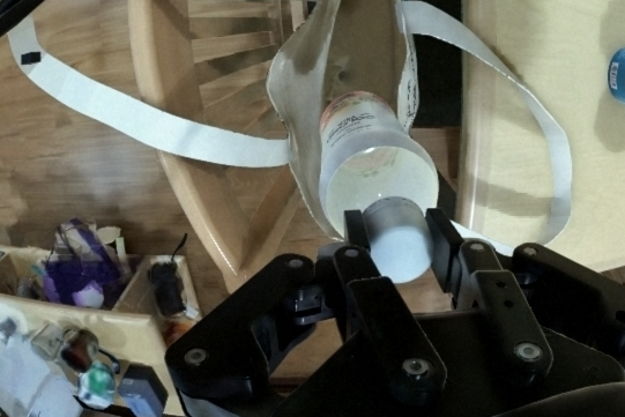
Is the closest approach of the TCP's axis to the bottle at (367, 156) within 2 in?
Yes.

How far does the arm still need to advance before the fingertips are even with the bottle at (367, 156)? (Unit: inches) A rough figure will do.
1 in.

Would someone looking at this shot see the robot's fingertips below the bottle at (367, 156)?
Yes.

